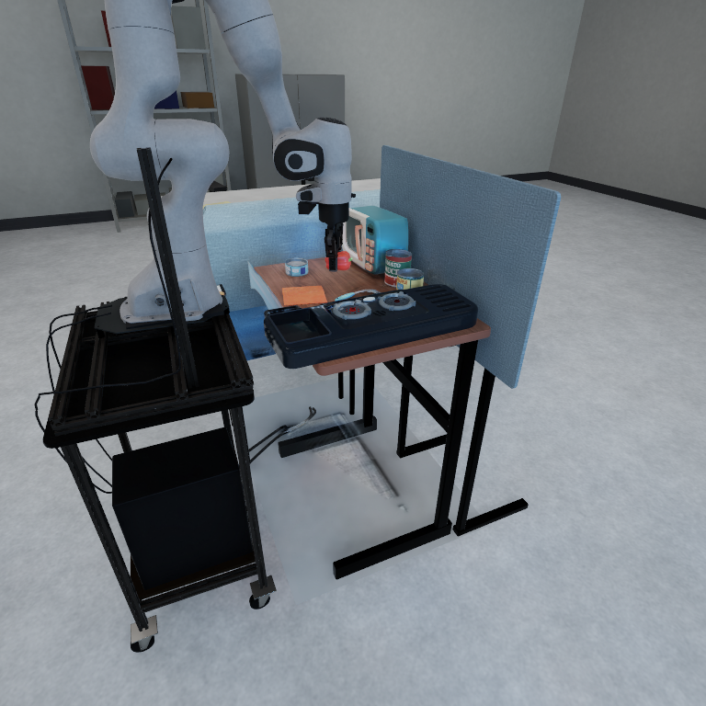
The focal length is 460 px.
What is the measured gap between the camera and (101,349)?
95.5 centimetres

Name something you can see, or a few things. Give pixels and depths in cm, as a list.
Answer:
- orange cloth (316, 297): 117.7 cm
- black toy stove (346, 337): 92.1 cm
- tomato sauce can (392, 260): 120.5 cm

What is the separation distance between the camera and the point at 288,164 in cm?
102.0

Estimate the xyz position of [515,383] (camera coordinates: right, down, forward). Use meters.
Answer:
(0.363, 0.069, 1.038)

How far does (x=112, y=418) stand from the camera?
2.684 ft

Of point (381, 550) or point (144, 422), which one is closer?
point (144, 422)

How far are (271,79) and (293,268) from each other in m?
0.457

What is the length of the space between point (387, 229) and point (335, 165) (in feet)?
0.818

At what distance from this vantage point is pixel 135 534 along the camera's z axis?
1001mm

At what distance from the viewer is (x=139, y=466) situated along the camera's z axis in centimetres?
103.6

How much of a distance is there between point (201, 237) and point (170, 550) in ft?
2.328

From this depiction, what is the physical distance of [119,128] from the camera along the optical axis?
850 mm

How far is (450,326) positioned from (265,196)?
4.929ft

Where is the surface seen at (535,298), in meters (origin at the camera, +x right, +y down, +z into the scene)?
(0.365, -0.110, 0.930)

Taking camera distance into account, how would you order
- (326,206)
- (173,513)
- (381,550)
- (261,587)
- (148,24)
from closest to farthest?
(148,24)
(173,513)
(326,206)
(261,587)
(381,550)

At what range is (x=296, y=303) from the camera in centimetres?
114.4

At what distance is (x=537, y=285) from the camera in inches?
36.07

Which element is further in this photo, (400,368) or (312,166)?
(400,368)
